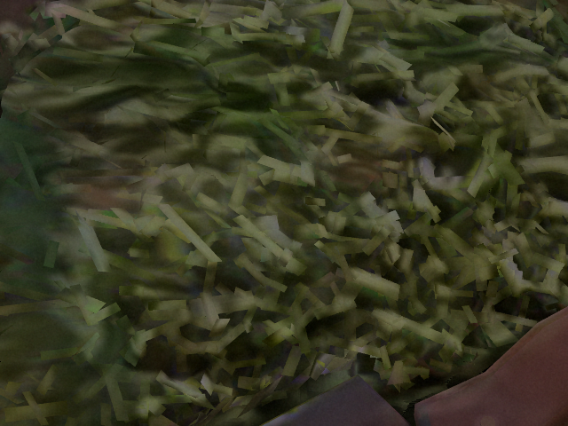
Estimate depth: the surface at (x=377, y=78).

Roughly 548 mm from the viewpoint.

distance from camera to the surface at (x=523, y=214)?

Roughly 545 mm from the viewpoint.

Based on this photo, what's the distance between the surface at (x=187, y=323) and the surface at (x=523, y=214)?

I'd say 119 mm.

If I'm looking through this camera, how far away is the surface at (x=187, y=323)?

Roughly 510 mm.

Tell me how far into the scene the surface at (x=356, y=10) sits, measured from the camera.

The surface at (x=356, y=10) sits about 583 mm away.

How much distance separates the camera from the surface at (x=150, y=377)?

Close to 507 mm.

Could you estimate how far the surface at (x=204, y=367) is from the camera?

The depth is 514 mm.

